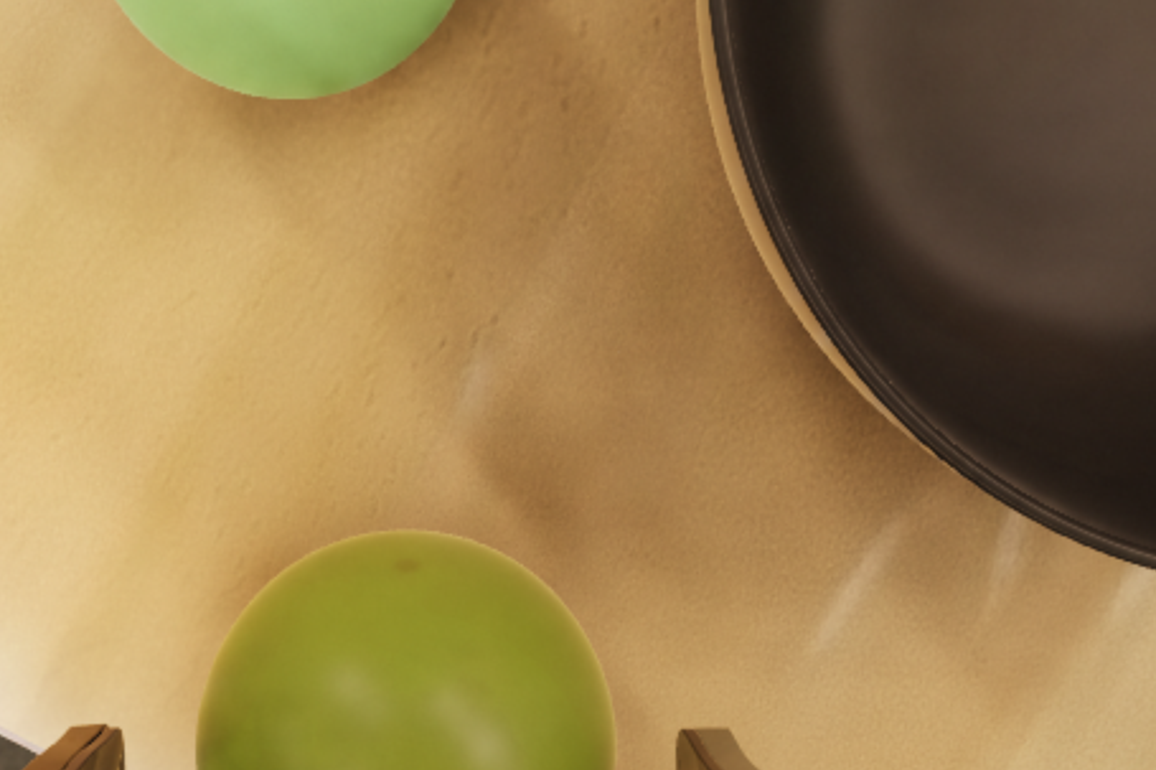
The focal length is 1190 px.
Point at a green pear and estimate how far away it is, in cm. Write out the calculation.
Location: (407, 743)
Opposite edges: (198, 714), (614, 723)
Span in the image = √((614 - 198)² + (723 - 714)²) = 416 px
Physical span ≈ 6.1 cm
Depth = focal length × physical span / span in the image = 1190 × 6.1 / 416 = 17.4 cm
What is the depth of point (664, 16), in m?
0.21
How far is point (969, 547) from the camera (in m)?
0.23
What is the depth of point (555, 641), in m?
0.17
